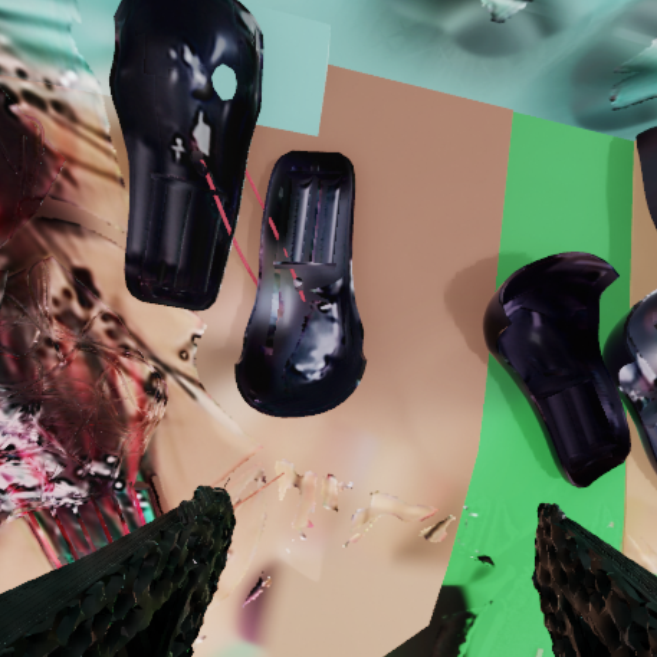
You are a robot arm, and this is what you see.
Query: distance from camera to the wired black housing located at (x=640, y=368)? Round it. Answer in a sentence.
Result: Along the camera's viewing axis, the wired black housing located at (x=640, y=368) is 23cm out.
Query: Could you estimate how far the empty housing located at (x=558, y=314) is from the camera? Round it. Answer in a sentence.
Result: Measured from the camera, the empty housing located at (x=558, y=314) is 23cm away.
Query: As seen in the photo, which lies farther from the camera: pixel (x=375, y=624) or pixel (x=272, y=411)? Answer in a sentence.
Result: Of pixel (x=375, y=624) and pixel (x=272, y=411), the more remote from the camera is pixel (x=375, y=624).
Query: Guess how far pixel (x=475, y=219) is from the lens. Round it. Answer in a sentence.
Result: Seen from the camera, pixel (x=475, y=219) lies at a depth of 24cm.
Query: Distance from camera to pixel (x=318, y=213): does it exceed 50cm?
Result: No.
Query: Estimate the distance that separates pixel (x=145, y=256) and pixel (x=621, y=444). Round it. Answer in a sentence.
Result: From pixel (x=145, y=256) to pixel (x=621, y=444) it is 30cm.
